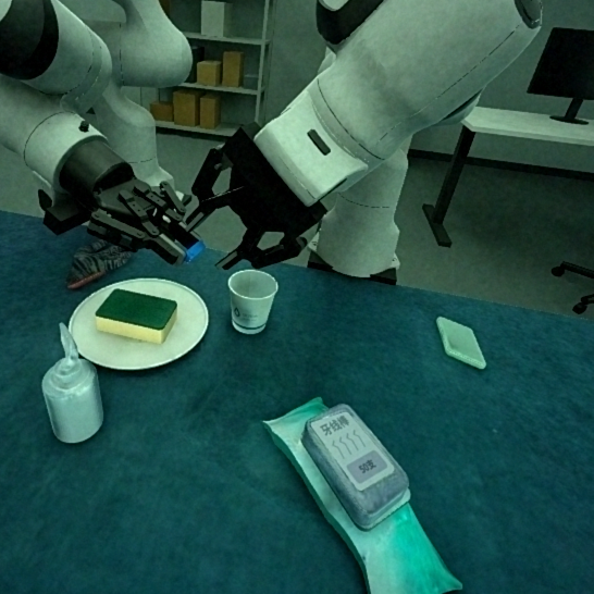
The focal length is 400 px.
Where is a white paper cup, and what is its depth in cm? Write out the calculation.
Pixel: (244, 289)
Edge pixels: (252, 269), (252, 333)
Apparent size = 333 - 269 = 64 px
Physical size ≈ 9.9 cm
Depth = focal length * physical size / apparent size = 400 * 9.9 / 64 = 61.9 cm
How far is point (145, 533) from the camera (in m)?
0.369
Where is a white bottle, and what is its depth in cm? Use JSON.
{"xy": [71, 423], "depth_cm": 42.0}
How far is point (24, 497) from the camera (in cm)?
38.7
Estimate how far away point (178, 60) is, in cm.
72.9
